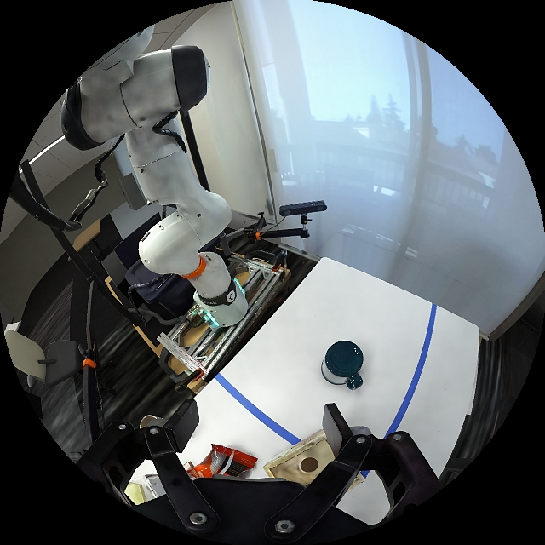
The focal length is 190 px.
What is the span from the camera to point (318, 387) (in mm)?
436

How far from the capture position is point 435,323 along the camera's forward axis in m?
0.472

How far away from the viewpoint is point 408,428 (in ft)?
0.934

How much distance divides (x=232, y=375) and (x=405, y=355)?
0.528 meters

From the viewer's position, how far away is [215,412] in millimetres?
417

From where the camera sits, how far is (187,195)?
0.314m

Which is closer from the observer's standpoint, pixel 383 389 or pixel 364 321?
pixel 383 389

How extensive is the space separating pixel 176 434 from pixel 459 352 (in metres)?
0.762

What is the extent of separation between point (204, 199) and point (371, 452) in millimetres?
431

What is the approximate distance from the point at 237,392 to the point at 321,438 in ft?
0.936

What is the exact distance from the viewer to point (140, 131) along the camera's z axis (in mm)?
178

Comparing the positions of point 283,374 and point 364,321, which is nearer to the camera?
point 283,374

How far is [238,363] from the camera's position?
1.715 ft

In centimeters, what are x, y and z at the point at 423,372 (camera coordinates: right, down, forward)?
(44.8, 29.7, 38.0)

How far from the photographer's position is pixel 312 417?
38.0 cm

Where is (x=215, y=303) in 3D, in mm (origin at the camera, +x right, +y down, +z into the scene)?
(-167, 90, 528)

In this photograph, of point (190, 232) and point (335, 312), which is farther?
point (335, 312)
